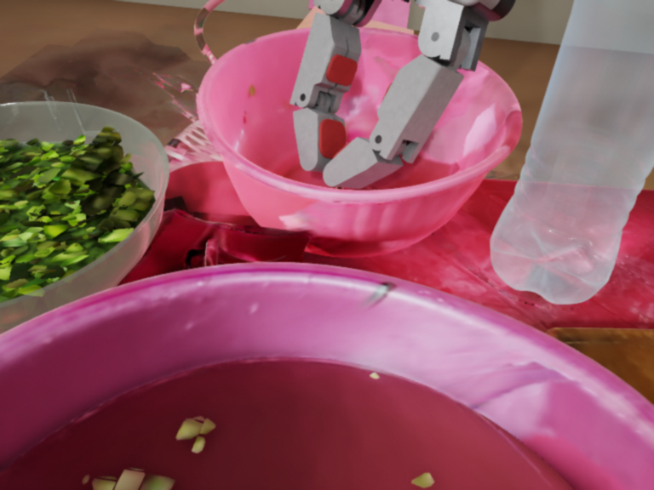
The spot at (489, 162) has a depth from the camera of 14.2 inches.
The z-distance from the camera to the spot at (268, 368) is 11.5 inches.
The spot at (287, 433) lies at roughly 10.4 inches from the camera.
The distance of the spot at (282, 276) from the spot at (489, 162) is about 6.6 inches.
Along the camera's viewing axis, the spot at (226, 304) is 10.9 inches out.
